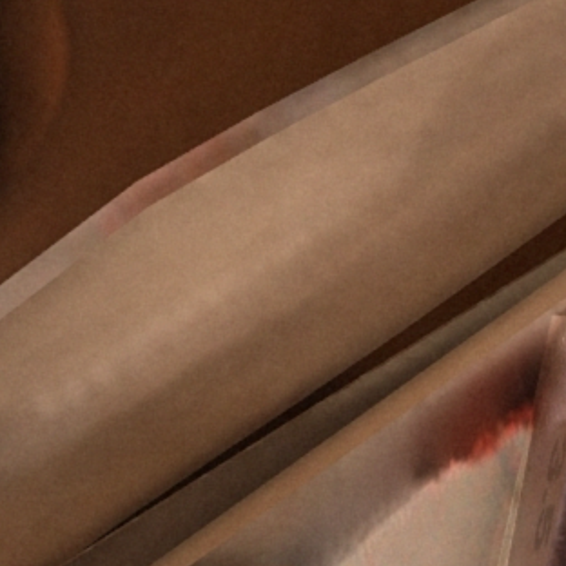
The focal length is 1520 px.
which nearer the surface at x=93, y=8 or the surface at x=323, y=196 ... surface at x=323, y=196
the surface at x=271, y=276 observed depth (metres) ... 0.16
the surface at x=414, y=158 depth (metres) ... 0.16
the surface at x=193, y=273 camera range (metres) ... 0.14
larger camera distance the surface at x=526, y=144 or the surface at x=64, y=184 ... surface at x=64, y=184
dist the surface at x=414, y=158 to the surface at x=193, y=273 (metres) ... 0.03
